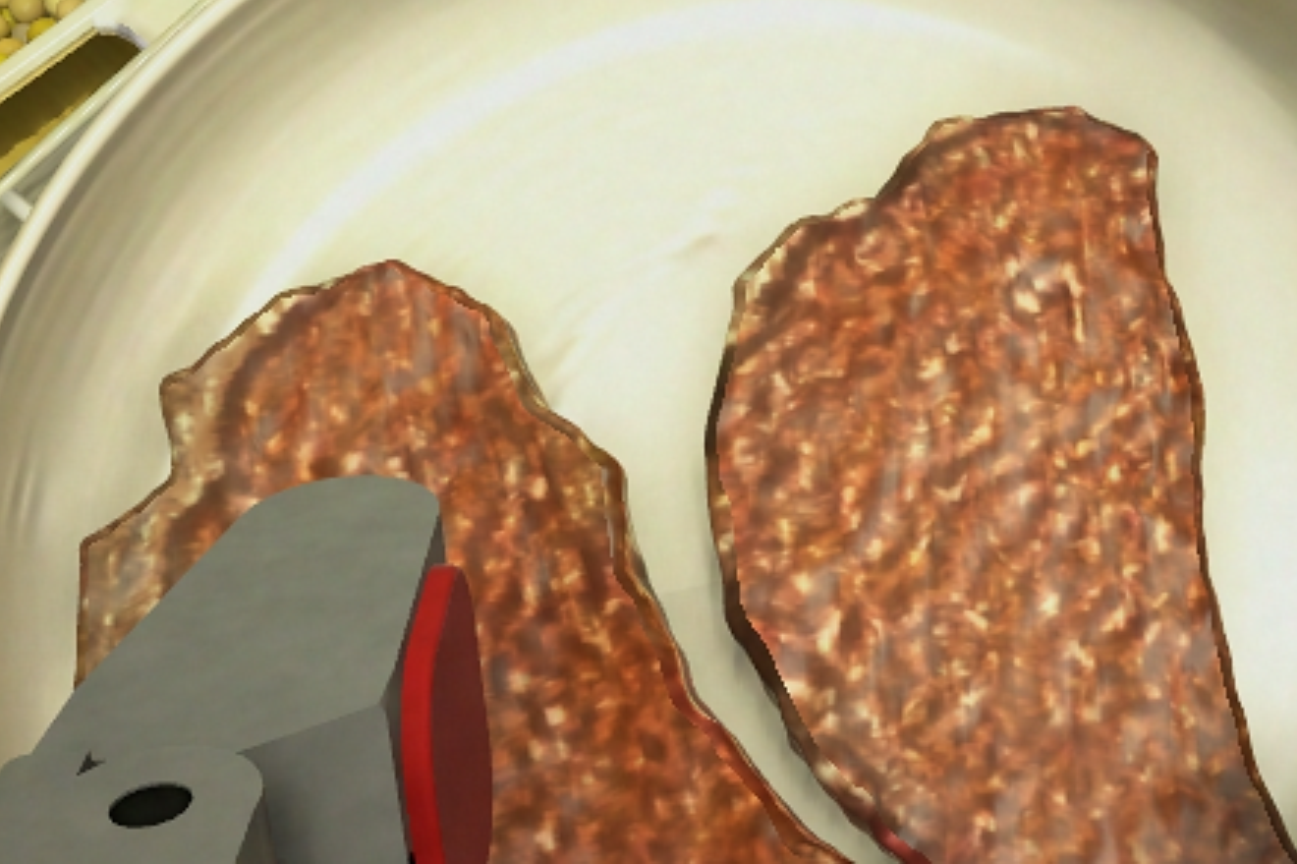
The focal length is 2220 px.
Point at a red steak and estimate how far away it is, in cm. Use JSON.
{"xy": [1009, 319], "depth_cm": 30.4}
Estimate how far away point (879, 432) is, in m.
0.298
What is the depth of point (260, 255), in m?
0.319
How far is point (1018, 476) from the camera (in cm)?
29.6
